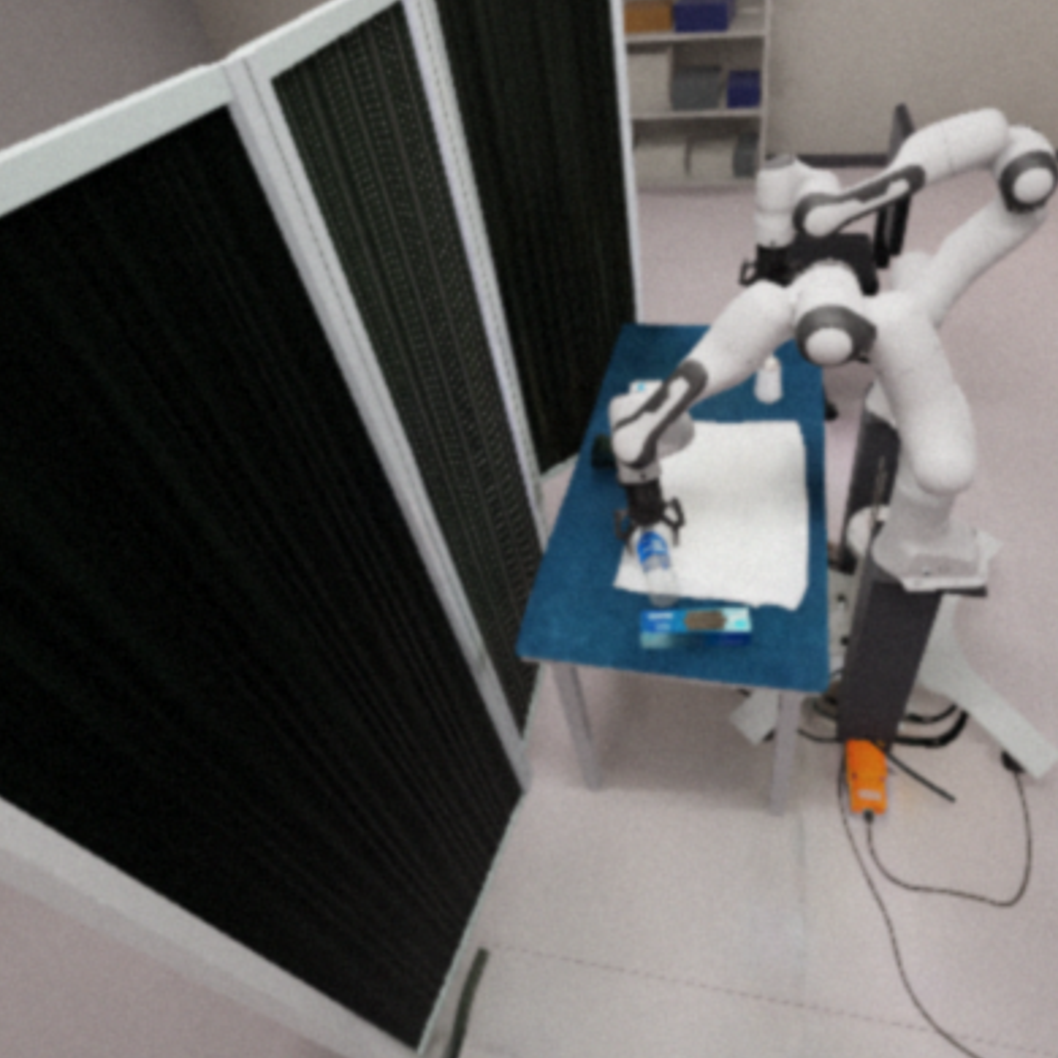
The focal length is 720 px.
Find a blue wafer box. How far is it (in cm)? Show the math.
Pixel: (676, 628)
Edge pixels: (640, 630), (750, 625)
Span in the image = sqrt((750 - 640)^2 + (630 - 625)^2) = 110 px
True span ≈ 20.9 cm
Distance from the camera = focal length * true span / span in the image = 720 * 20.9 / 110 = 136.8 cm
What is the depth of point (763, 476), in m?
1.715
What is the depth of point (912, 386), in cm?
117.1
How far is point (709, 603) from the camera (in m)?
1.465
